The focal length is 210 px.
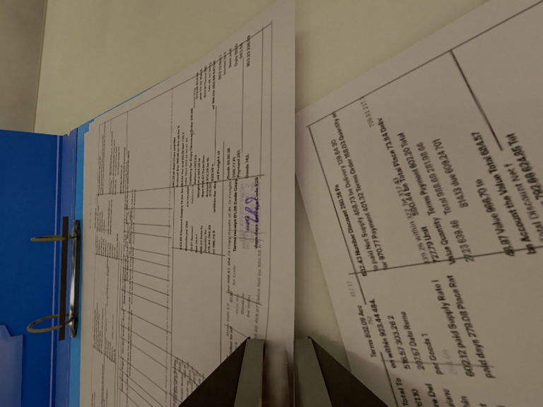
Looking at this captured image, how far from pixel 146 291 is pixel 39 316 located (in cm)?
20.7

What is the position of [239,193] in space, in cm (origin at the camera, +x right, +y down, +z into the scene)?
(-1.5, -0.4, 9.7)

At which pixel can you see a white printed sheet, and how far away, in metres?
(85,158), 0.212 metres

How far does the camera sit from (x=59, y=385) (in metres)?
0.23

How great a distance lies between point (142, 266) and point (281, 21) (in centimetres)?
16.1

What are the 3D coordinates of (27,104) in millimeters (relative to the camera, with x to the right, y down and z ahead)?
(-370, -149, 323)

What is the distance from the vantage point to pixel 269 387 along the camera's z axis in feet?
0.23

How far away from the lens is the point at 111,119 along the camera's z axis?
0.18m

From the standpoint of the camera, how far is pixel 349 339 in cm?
8.1

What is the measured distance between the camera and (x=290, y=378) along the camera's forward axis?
78 mm

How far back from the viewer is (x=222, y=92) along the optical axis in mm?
108

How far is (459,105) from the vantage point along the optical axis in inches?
2.62

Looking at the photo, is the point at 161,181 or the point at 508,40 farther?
the point at 161,181

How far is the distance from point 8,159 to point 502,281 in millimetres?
398

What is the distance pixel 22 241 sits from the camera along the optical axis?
0.23 m

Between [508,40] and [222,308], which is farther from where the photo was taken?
[222,308]

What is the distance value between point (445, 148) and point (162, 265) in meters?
0.15
